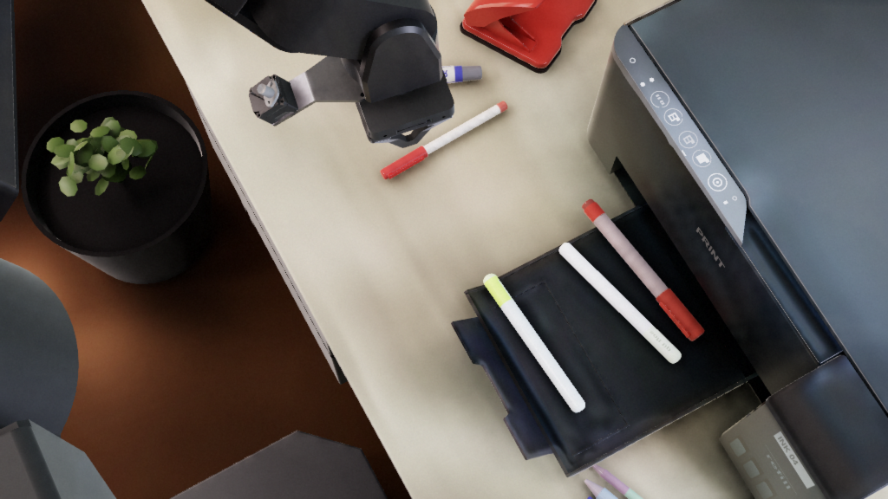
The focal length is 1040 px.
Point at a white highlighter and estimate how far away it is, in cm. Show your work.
Pixel: (534, 345)
Edges: (505, 302), (581, 410)
Size in pixels = sqrt((581 - 505)**2 + (410 - 302)**2) = 132 px
True size ~ 10.5 cm
Distance from the camera = focal length * true size / size in pixels = 1040 * 10.5 / 132 = 82.7 cm
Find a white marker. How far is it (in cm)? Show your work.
Pixel: (645, 325)
Edges: (561, 245), (647, 330)
Size in pixels = sqrt((647 - 561)**2 + (330 - 245)**2) = 121 px
True size ~ 9.9 cm
Distance from the camera = focal length * true size / size in pixels = 1040 * 9.9 / 121 = 85.1 cm
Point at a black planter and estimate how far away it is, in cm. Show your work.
Pixel: (100, 198)
Edges: (40, 130), (211, 230)
Size in pixels = sqrt((211 - 40)**2 + (230 - 130)**2) = 198 px
True size ~ 29.1 cm
Distance from the camera = focal length * true size / size in pixels = 1040 * 29.1 / 198 = 152.8 cm
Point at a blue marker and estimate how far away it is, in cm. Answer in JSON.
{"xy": [461, 75], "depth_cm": 95.5}
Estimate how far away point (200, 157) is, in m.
1.568
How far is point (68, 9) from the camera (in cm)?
185.8
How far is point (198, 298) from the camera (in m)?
1.666
